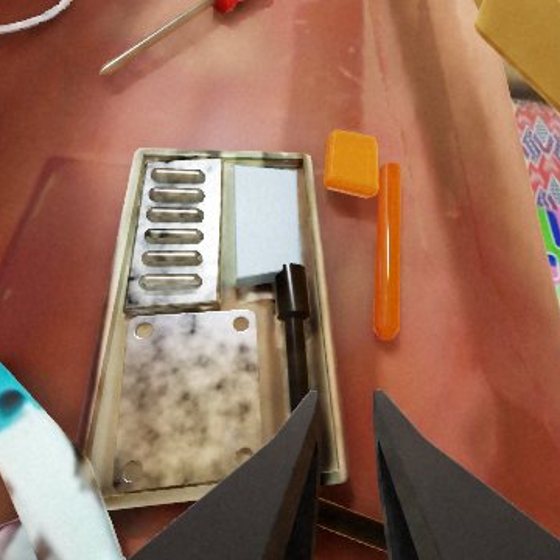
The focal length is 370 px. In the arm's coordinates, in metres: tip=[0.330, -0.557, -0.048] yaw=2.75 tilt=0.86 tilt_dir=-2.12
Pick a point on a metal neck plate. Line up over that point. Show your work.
Metal neck plate: at (165, 374)
Going straight down, the gripper lands at: (333, 416)
Error right in the picture ≈ -0.065 m
Error up in the picture ≈ 0.015 m
Picture right, in the arm's axes = (cos(yaw), sin(yaw)) = (cos(2.75), sin(2.75)) = (-0.924, 0.382)
Picture up, in the arm's axes = (-sin(yaw), cos(yaw)) = (-0.382, -0.924)
Move = error right · picture right + error up · picture up = -0.065 · (-0.924, 0.382) + 0.015 · (-0.382, -0.924) = (0.054, -0.039) m
New position = tip + move = (0.330, -0.557) + (0.054, -0.039) = (0.384, -0.596) m
Length of the move = √(0.054² + (-0.039)²) = 0.067 m
Lined up before moving (within 0.02 m)? 0.067 ≥ 0.02, so no
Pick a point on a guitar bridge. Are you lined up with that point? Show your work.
Guitar bridge: at (187, 274)
Going straight down, the gripper lands at: (333, 416)
Error right in the picture ≈ -0.061 m
Error up in the picture ≈ 0.055 m
Picture right, in the arm's axes = (cos(yaw), sin(yaw)) = (cos(2.75), sin(2.75)) = (-0.924, 0.382)
Picture up, in the arm's axes = (-sin(yaw), cos(yaw)) = (-0.382, -0.924)
Move = error right · picture right + error up · picture up = -0.061 · (-0.924, 0.382) + 0.055 · (-0.382, -0.924) = (0.035, -0.074) m
New position = tip + move = (0.330, -0.557) + (0.035, -0.074) = (0.365, -0.631) m
Length of the move = √(0.035² + (-0.074)²) = 0.082 m
Lined up (within 0.02 m)? 0.082 ≥ 0.02, so no
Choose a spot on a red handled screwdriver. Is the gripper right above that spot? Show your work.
Red handled screwdriver: at (171, 25)
Going straight down, the gripper lands at: (333, 416)
Error right in the picture ≈ -0.095 m
Error up in the picture ≈ 0.225 m
Picture right, in the arm's axes = (cos(yaw), sin(yaw)) = (cos(2.75), sin(2.75)) = (-0.924, 0.382)
Picture up, in the arm's axes = (-sin(yaw), cos(yaw)) = (-0.382, -0.924)
Move = error right · picture right + error up · picture up = -0.095 · (-0.924, 0.382) + 0.225 · (-0.382, -0.924) = (0.002, -0.244) m
New position = tip + move = (0.330, -0.557) + (0.002, -0.244) = (0.332, -0.801) m
Length of the move = √(0.002² + (-0.244)²) = 0.244 m
Lined up (within 0.02 m)? 0.244 ≥ 0.02, so no
